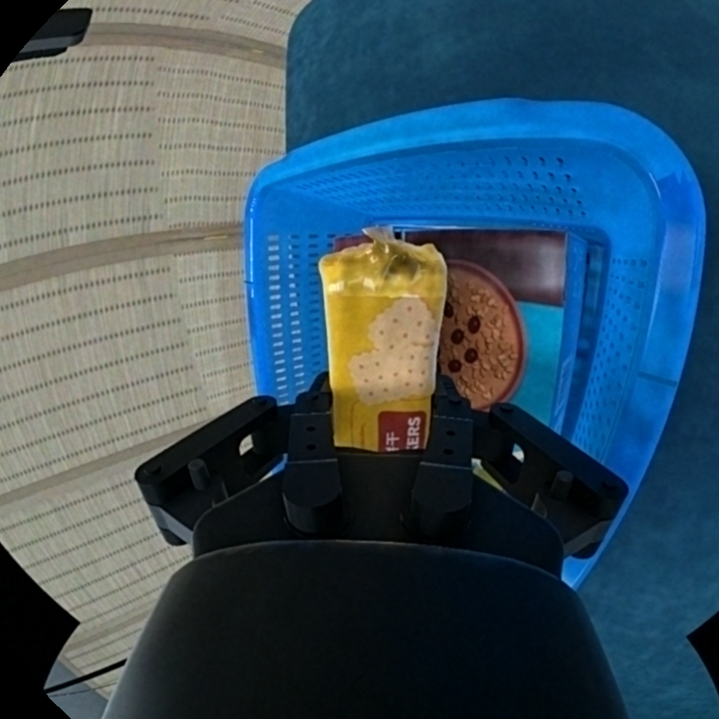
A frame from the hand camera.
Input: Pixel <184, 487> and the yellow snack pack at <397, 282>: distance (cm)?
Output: Around 9.0 cm.
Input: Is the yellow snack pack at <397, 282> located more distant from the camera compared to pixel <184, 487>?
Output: Yes.
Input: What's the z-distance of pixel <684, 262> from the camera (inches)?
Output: Roughly 2.3 in.
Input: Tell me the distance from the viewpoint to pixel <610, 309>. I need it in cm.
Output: Estimated at 13.0 cm.
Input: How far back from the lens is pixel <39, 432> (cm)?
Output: Pixel <39, 432> sits about 52.9 cm away.
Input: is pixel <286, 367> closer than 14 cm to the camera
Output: No.
